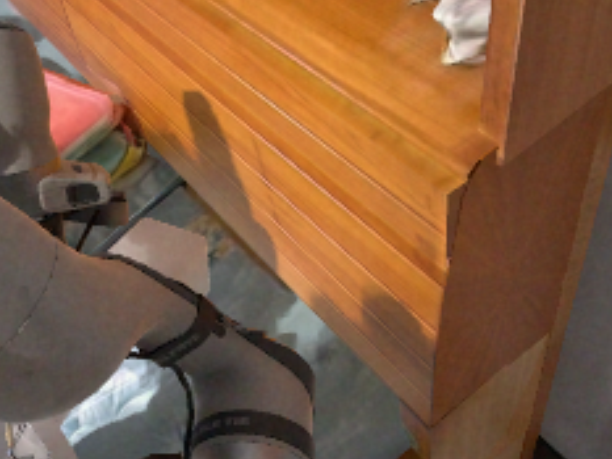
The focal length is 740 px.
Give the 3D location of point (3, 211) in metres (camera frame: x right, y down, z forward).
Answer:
(-0.169, -0.010, 0.393)

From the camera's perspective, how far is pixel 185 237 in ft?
2.911

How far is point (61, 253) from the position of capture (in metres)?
0.418

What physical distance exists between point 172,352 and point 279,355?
3.81 inches

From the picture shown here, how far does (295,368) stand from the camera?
61.4cm

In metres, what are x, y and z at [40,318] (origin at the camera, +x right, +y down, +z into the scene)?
(-0.144, 0.049, 0.389)

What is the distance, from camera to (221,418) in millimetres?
569

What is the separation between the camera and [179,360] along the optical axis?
579 millimetres

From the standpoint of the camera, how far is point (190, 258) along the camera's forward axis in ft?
2.844

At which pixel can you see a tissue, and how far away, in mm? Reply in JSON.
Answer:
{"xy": [463, 6], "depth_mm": 540}

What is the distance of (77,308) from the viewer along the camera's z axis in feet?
1.344

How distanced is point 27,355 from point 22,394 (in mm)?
26

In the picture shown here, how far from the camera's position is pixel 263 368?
0.596 meters
